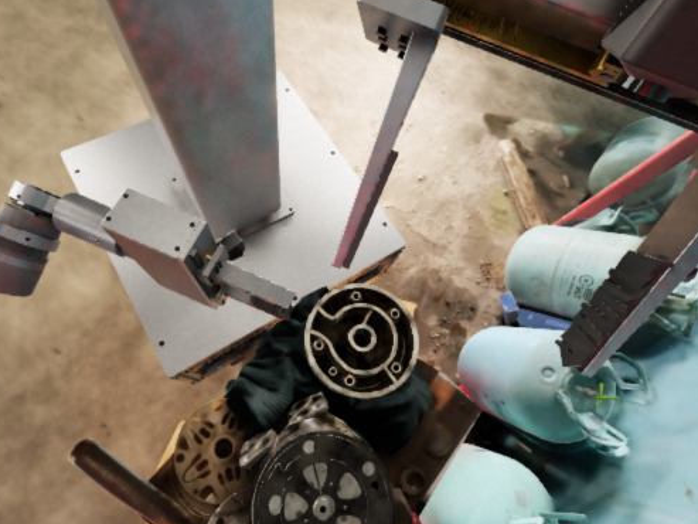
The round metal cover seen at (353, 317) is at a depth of 39.9 centimeters.
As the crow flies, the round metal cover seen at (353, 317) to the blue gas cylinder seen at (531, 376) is 55.9 centimeters.
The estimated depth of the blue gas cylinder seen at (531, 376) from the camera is 76.5 centimeters.
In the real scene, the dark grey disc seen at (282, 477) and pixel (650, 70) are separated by 31.1 centimeters, point to point.
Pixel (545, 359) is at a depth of 77.0 centimeters.
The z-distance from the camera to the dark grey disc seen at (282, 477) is 27.1 centimeters.
